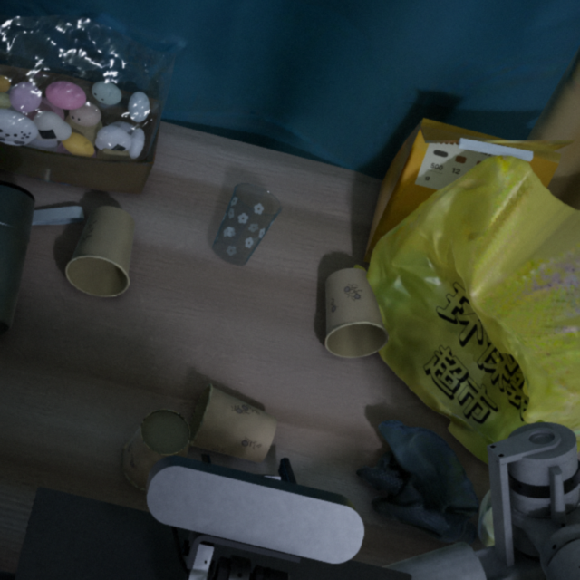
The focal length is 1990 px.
What's the distance from my viewpoint to pixel (294, 575)? Tell me briefly.
Pixel (294, 575) has a depth from the camera of 1.55 m.
As seen in the photo, which lies farther from the camera: the beige paper cup at (216, 421) or pixel (307, 525)? Answer in a sentence.
Of the beige paper cup at (216, 421) and pixel (307, 525), the more remote from the camera is the beige paper cup at (216, 421).
depth of the clear plastic cup at (242, 208)
Answer in a sentence.
From the viewpoint of this photo, the clear plastic cup at (242, 208) is 2.29 m away.
Estimate depth: the clear plastic bag at (55, 107). Answer in a sentence.
The distance from the camera to the clear plastic bag at (55, 107) comes out to 2.22 m.
distance from camera to pixel (476, 291)? Answer in a sentence.
The estimated depth of pixel (476, 291) from the camera is 2.10 m.
From the viewpoint of this shot, is pixel (462, 482) under 1 m away? (yes/no)
no
